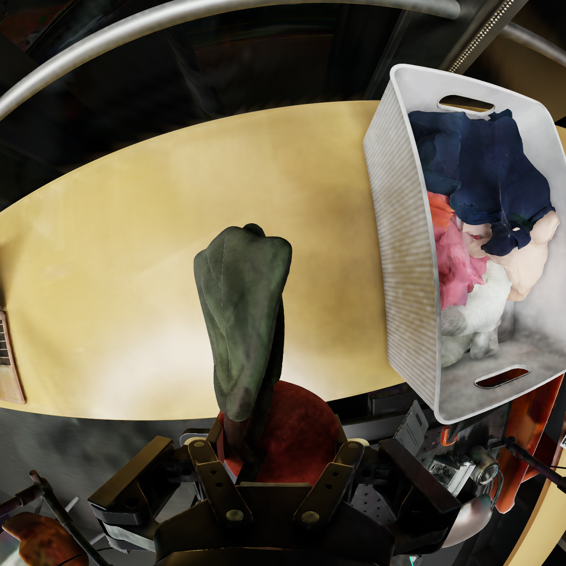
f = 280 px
How much left-right adjustment before the fingers are lined up with the dark blue cloth at x=506, y=184?

right by 0.318 m

how far in front of the tool tip is the dark blue cloth at x=506, y=184, along the approach

around 0.112 m

